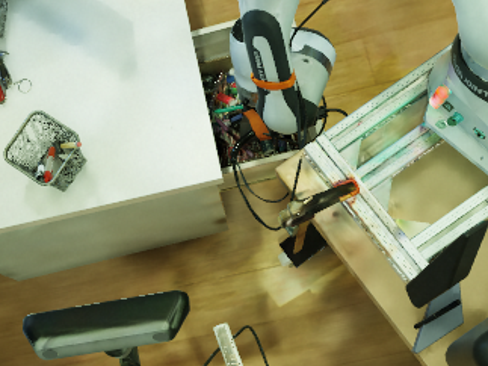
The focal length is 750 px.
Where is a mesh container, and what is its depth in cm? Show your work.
Pixel: (77, 167)
Edges: (16, 130), (79, 172)
Size in pixels = sqrt((79 - 16)^2 + (172 - 130)^2) = 76 px
Actual size: about 12.7 cm
Depth = focal length * actual size / size in pixels = 750 * 12.7 / 76 = 125.3 cm
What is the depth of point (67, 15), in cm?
132.5
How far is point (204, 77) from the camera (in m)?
1.610
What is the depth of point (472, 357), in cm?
90.4
